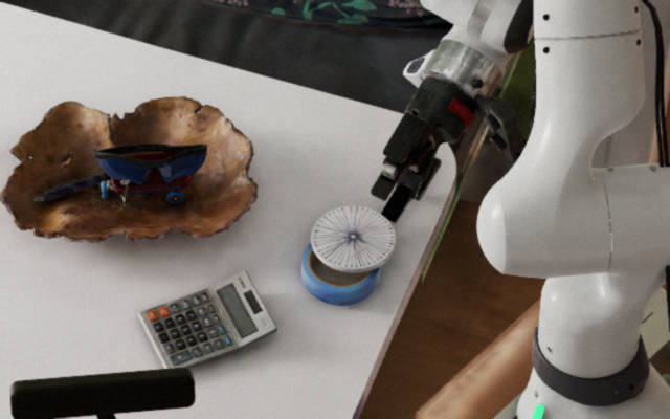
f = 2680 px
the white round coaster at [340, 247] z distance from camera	11 feet
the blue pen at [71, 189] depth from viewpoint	11 feet
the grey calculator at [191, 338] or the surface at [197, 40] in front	the grey calculator at [191, 338]
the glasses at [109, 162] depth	11 feet
